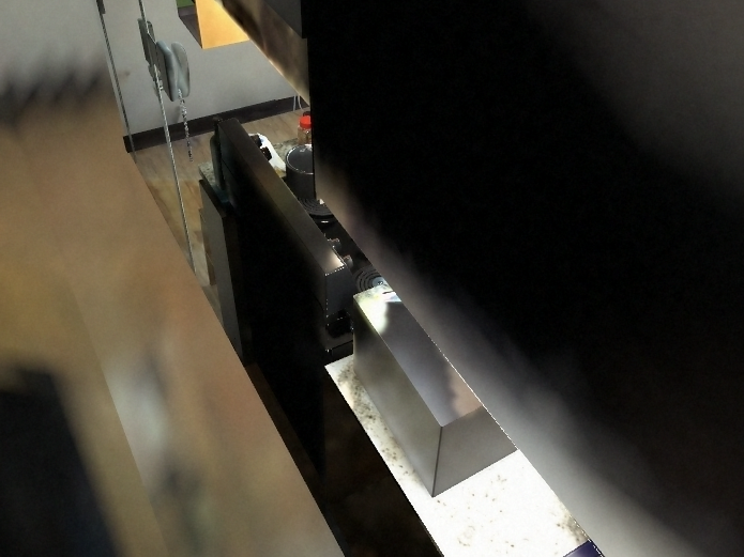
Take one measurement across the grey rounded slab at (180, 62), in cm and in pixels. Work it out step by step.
Actual size: about 19.3 cm
Opposite edges: (178, 41), (185, 97)
Apparent size = sqrt((185 - 178)^2 + (97 - 41)^2) = 56 px
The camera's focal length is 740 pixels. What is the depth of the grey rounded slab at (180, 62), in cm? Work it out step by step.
Depth = focal length * actual size / apparent size = 740 * 19.3 / 56 = 255.0 cm
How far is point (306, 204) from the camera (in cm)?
243.1
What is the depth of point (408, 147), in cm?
115.5
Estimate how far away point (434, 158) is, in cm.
109.6
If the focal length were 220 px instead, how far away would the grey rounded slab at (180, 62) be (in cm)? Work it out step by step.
Depth = focal length * actual size / apparent size = 220 * 19.3 / 56 = 75.8 cm
